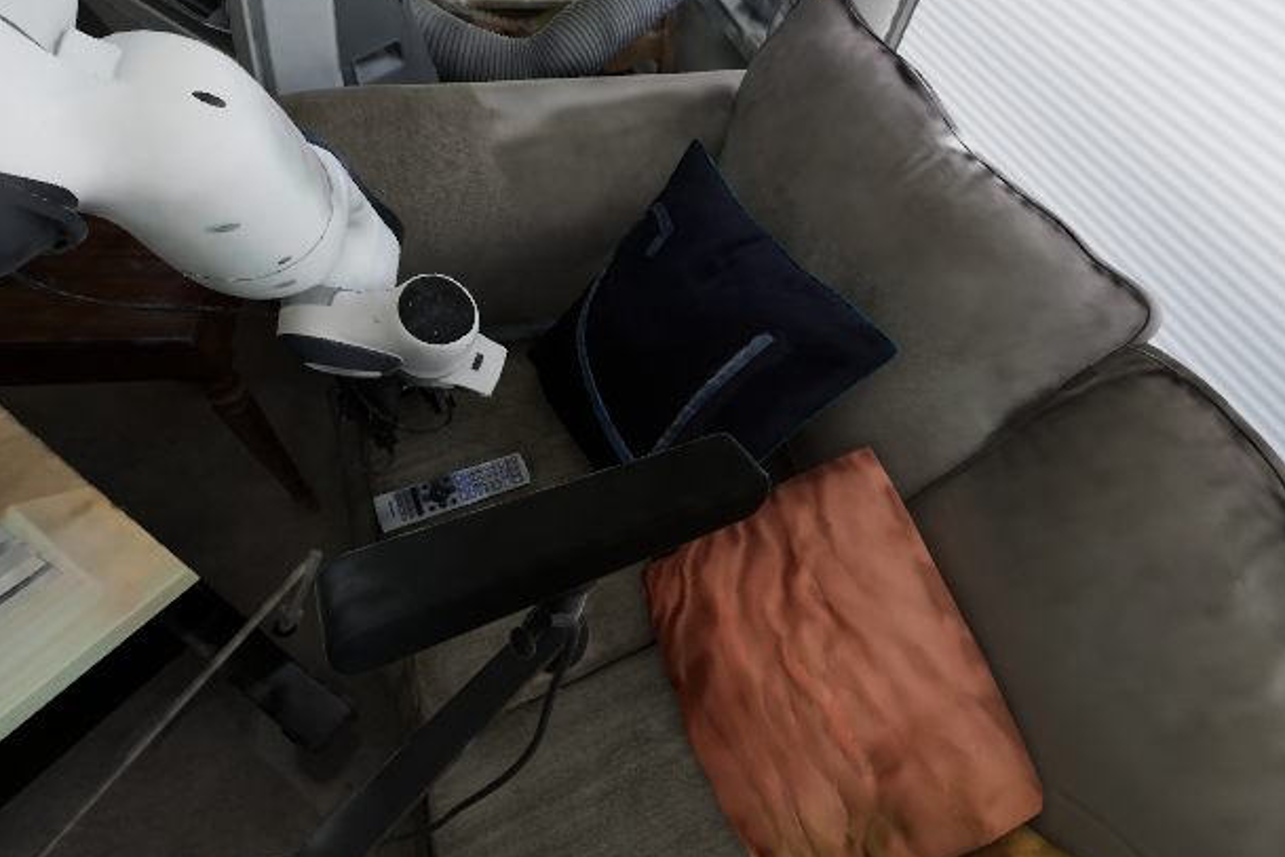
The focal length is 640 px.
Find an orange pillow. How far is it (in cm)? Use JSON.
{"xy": [785, 653], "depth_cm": 68.8}
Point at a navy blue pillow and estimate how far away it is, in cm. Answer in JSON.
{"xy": [726, 321], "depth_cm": 75.8}
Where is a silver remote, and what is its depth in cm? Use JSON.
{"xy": [448, 490], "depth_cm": 84.0}
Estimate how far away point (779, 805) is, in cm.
65.1
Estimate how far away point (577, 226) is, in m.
1.01
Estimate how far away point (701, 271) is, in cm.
78.5
